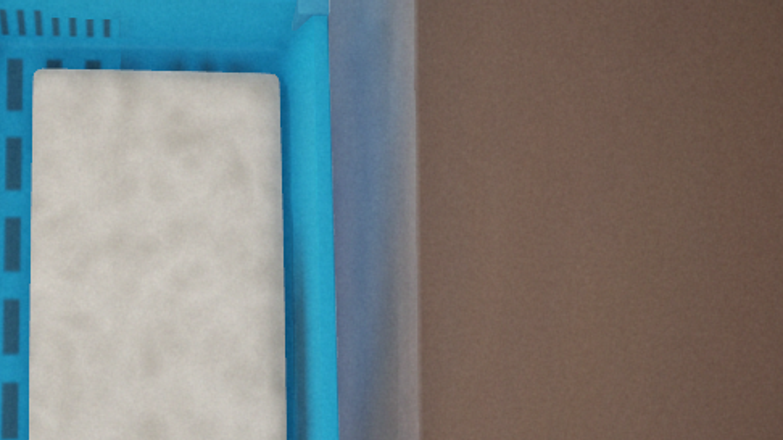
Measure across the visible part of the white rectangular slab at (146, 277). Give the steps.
Real size ≈ 12.4 cm
Edges: (31, 277), (283, 277)
Apparent size = 283 − 31 = 252 px
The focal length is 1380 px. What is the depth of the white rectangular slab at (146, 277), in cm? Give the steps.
Depth = focal length × real size / apparent size = 1380 × 12.4 / 252 = 67.9 cm
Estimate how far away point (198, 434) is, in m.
0.67
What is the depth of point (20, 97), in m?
0.71
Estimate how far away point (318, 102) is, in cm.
68.7
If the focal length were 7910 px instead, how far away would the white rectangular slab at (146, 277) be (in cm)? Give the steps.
Depth = focal length × real size / apparent size = 7910 × 12.4 / 252 = 389.2 cm
